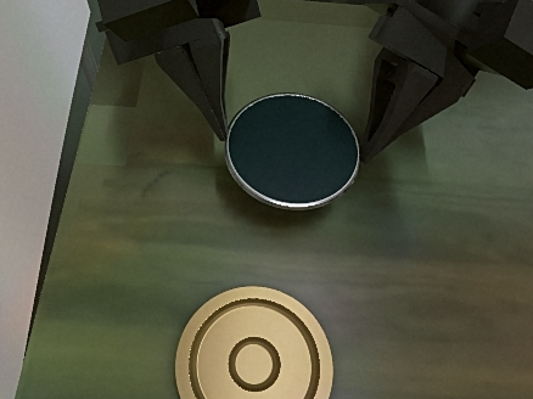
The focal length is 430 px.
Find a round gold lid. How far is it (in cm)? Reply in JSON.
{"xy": [248, 346], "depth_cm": 31.5}
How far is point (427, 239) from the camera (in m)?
0.362
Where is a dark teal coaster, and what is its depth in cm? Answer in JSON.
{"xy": [306, 168], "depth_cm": 32.7}
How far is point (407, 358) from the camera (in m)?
0.320
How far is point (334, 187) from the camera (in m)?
0.321
